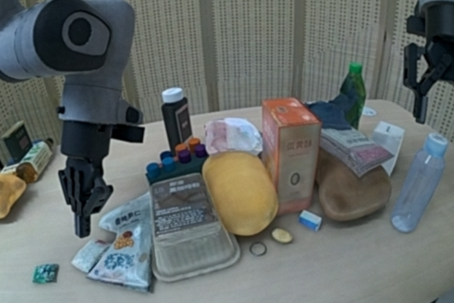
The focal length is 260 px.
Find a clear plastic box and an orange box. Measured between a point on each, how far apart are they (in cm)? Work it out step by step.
Clear plastic box: pixel (201, 245), depth ~ 33.5 cm
Orange box: pixel (294, 125), depth ~ 33.0 cm
Difference across the image ~ 19.8 cm
Depth difference = 33.5 - 33.0 = 0.5 cm
Distance = sqrt(difference across the image**2 + depth difference**2) = sqrt(19.8**2 + 0.5**2) = 19.8 cm
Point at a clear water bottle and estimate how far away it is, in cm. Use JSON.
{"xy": [422, 195], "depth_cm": 32.6}
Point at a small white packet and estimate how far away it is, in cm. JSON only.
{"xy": [81, 259], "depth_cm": 35.3}
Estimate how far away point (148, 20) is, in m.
1.134
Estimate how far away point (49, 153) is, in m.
0.612
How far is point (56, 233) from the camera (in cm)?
40.9
